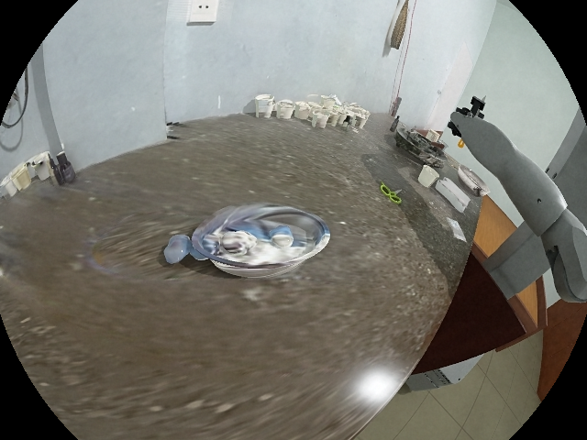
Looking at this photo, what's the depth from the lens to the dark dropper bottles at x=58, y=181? 25 cm
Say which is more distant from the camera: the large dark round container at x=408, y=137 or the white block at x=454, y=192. the large dark round container
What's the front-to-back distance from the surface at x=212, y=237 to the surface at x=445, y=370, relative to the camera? 36 cm
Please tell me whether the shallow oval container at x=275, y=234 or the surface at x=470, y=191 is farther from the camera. the surface at x=470, y=191
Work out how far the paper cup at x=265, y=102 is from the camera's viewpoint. 56 cm
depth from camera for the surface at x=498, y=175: 28 cm
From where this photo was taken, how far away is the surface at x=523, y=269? 40 cm
